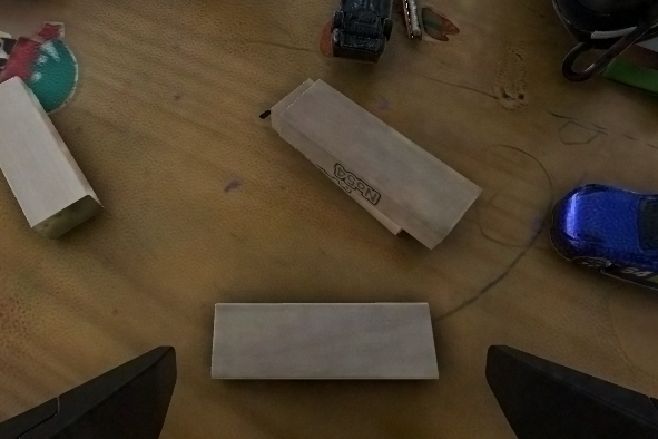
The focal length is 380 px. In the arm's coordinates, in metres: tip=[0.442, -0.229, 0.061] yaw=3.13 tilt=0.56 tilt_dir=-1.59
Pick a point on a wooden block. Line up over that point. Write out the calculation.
Wooden block: pixel (238, 332)
Spot straight below the gripper: (323, 366)
Gap right in the picture ≈ -0.029 m
Gap up in the picture ≈ 0.011 m
Picture right, in the arm's axes = (cos(yaw), sin(yaw)) = (cos(3.13), sin(3.13)) = (-1.000, 0.012)
Picture up, in the arm's axes = (-sin(yaw), cos(yaw)) = (-0.012, -1.000)
Move = gap right × picture right + gap up × picture up = -0.029 × (-1.000, 0.012) + 0.011 × (-0.012, -1.000) = (0.029, -0.011) m
Target = tip + move = (0.442, -0.229) + (0.029, -0.011) = (0.471, -0.240) m
Length of the move = √(0.029² + (-0.011)²) = 0.031 m
Already lined up (within 0.02 m)? 0.031 ≥ 0.02, so no
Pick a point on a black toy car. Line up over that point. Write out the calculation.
Black toy car: pixel (369, 27)
Spot straight below the gripper: (323, 366)
Gap right in the picture ≈ 0.025 m
Gap up in the picture ≈ 0.144 m
Picture right, in the arm's axes = (cos(yaw), sin(yaw)) = (cos(3.13), sin(3.13)) = (-1.000, 0.012)
Picture up, in the arm's axes = (-sin(yaw), cos(yaw)) = (-0.012, -1.000)
Move = gap right × picture right + gap up × picture up = 0.025 × (-1.000, 0.012) + 0.144 × (-0.012, -1.000) = (-0.027, -0.144) m
Target = tip + move = (0.442, -0.229) + (-0.027, -0.144) = (0.415, -0.373) m
Length of the move = √((-0.027)² + (-0.144)²) = 0.147 m
Already lined up (within 0.02 m)? 0.147 ≥ 0.02, so no
